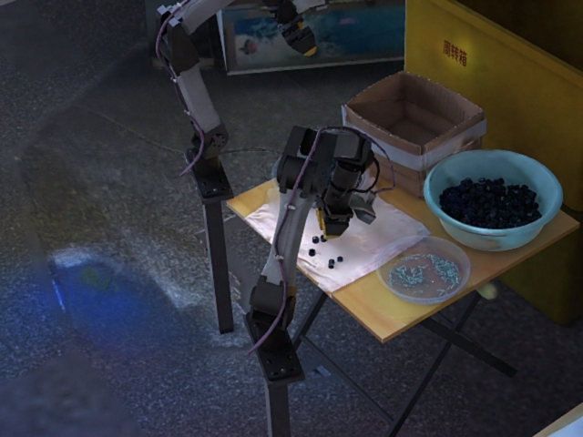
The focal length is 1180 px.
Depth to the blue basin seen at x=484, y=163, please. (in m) approximately 2.83 metres
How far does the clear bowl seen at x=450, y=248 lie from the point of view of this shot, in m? approximately 2.65 metres
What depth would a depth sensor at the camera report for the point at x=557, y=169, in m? approximately 2.98 metres
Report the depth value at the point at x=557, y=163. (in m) approximately 2.97 metres
